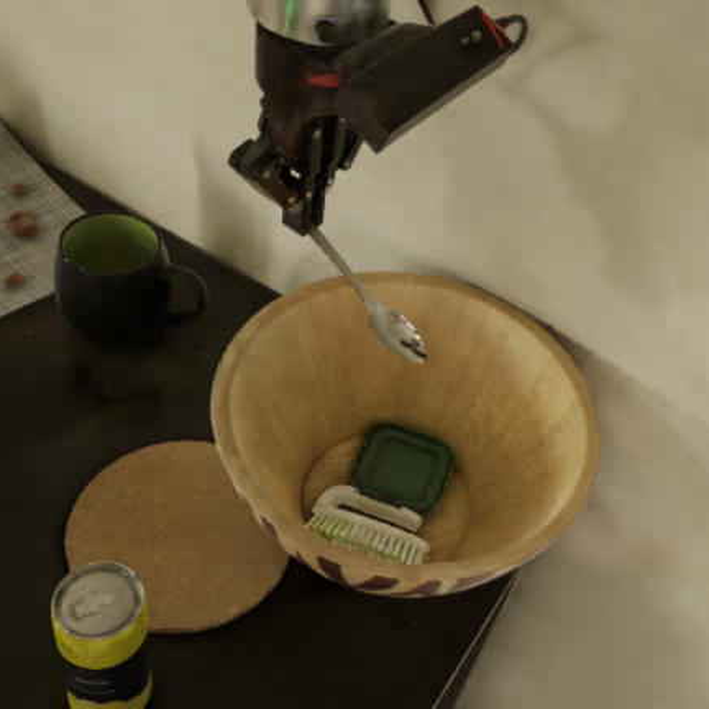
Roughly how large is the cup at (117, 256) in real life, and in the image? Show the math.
Real size ≈ 12.6 cm
Endpoints: (100, 210), (147, 338)
Apparent size = √((147 − 100)² + (338 − 210)²) = 136 px
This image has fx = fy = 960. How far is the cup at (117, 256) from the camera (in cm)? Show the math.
Distance from the camera = focal length × real size ÷ apparent size = 960 × 12.6 ÷ 136 = 88.9 cm
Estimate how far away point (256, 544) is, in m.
0.815
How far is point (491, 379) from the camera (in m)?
0.889
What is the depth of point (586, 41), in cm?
68.9
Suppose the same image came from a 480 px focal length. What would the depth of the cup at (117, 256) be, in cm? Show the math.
Distance from the camera = focal length × real size ÷ apparent size = 480 × 12.6 ÷ 136 = 44.5 cm
